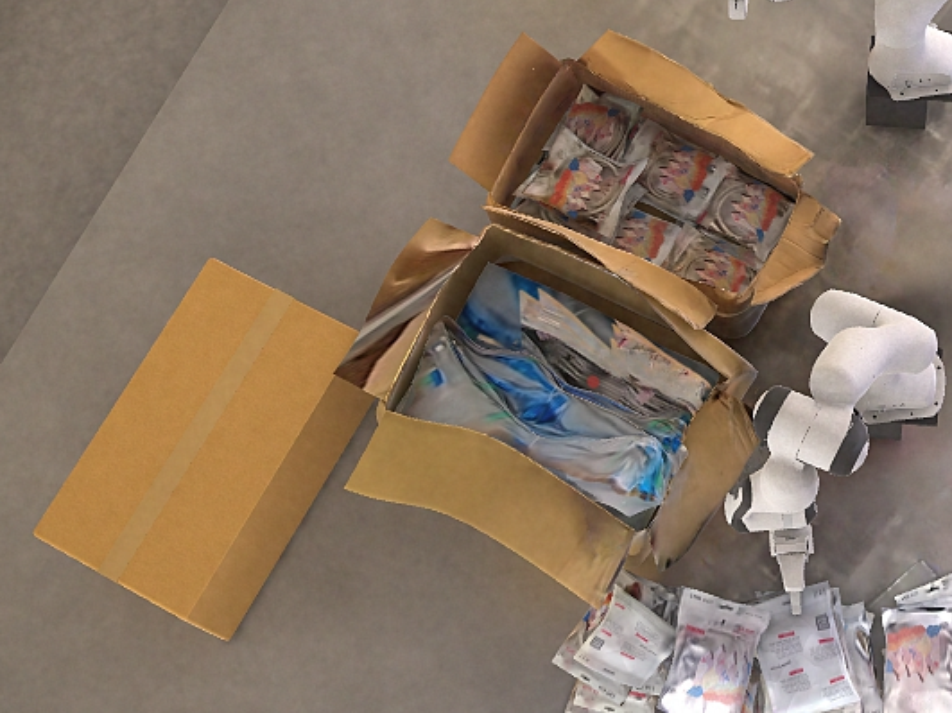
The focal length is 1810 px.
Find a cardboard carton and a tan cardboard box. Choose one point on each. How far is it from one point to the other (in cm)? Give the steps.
Cardboard carton: at (242, 441), depth: about 385.4 cm
Tan cardboard box: at (502, 511), depth: about 369.7 cm
Offset across the image: about 58.3 cm
Depth offset = 385.4 - 369.7 = 15.7 cm
Total distance = sqrt(offset across the image^2 + depth offset^2) = sqrt(58.3^2 + 15.7^2) = 60.4 cm
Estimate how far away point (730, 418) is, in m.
3.872
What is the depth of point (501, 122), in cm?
399.1
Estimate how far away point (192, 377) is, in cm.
391.4
